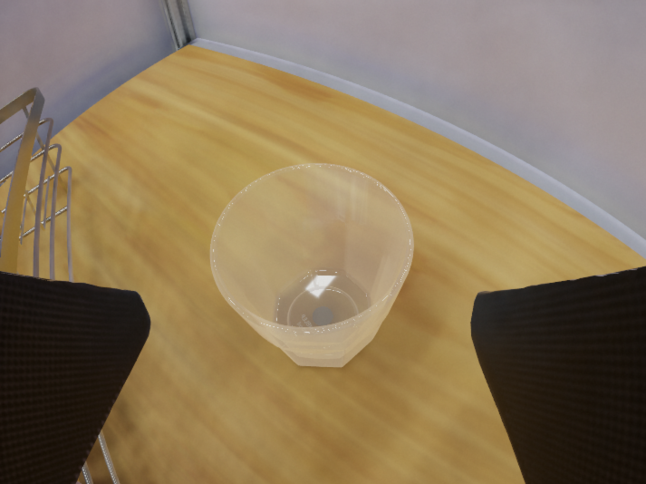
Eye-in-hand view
Q: lateral offset of the silver wire dish rack near (15, 105) from the end effector's fingertips. Report lengths in millimeters. 286 to the left
Tell the distance of the fingers tips to pixel (188, 179). Report lengths in millimeters. Digits only. 252
how far from pixel (408, 481) are the gripper tips right now
Report lengths in millimeters. Digits only. 153
Is the clear cup near (344, 240) within 25 millimeters of the gripper's line of approach? Yes or no? No
Does pixel (602, 96) appear on the left or right relative to the tool tip? right
200 millimeters forward along the gripper axis — would that still leave it short of the clear cup near (344, 240)? Yes or no? No
